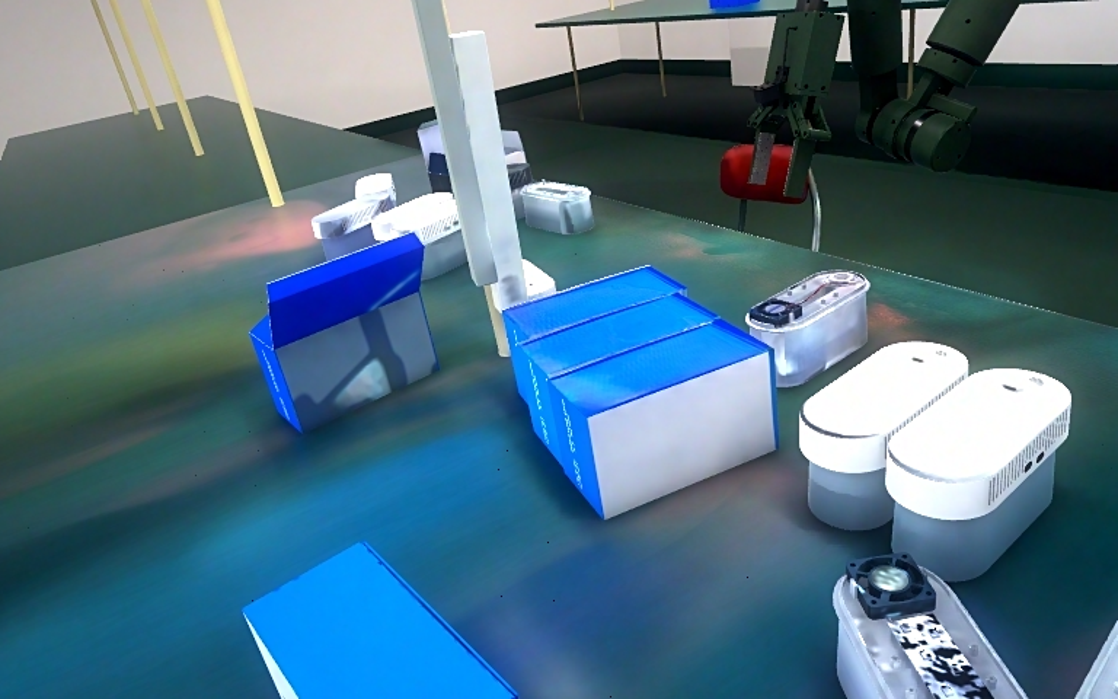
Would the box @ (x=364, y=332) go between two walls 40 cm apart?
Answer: yes
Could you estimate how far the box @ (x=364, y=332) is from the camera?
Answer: about 89.4 cm
